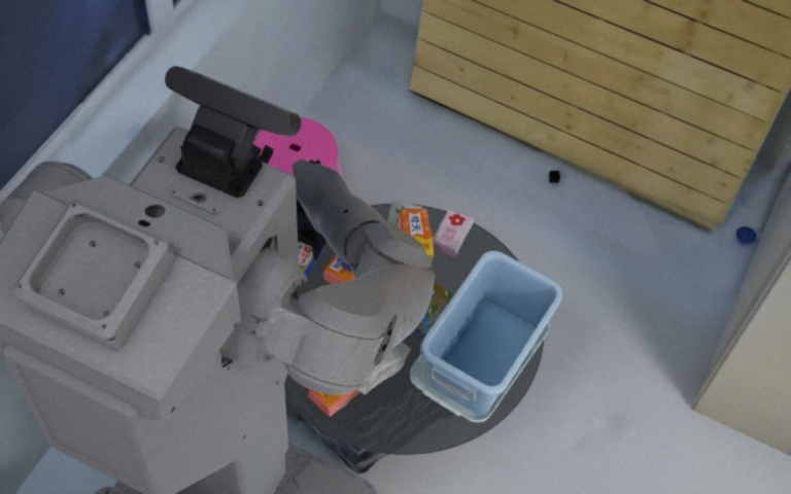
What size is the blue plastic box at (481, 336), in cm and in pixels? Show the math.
Physical size ≈ 30.5 cm
Endpoints: (444, 395), (526, 266)
Size in the image = sqrt((526 - 444)^2 + (395 - 266)^2) = 153 px
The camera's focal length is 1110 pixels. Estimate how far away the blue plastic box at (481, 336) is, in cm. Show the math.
Depth = focal length * physical size / size in the image = 1110 * 30.5 / 153 = 221.3 cm
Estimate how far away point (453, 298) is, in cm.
218.4
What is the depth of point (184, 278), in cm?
125.1
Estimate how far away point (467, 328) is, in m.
2.33
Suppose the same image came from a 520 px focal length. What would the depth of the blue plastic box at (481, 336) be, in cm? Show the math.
Depth = focal length * physical size / size in the image = 520 * 30.5 / 153 = 103.7 cm
